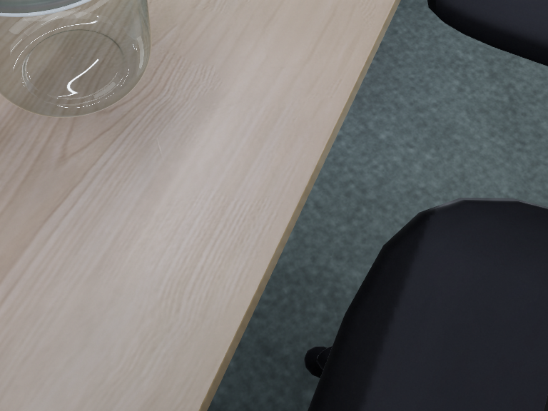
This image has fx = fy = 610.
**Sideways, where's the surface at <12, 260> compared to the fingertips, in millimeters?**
97mm to the left, more or less.

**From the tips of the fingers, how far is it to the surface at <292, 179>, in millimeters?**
Around 163mm, I'd say.

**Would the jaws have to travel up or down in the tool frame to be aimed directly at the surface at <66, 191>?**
The gripper should go down.

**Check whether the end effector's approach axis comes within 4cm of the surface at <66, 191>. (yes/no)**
No.

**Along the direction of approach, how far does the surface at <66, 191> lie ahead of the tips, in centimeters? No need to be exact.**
Roughly 15cm.

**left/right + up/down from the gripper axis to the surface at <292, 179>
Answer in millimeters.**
Shift 13mm to the right and 25mm down.

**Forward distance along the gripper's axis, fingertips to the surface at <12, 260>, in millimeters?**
Still 126mm.

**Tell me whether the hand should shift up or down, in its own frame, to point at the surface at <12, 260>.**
It's down.

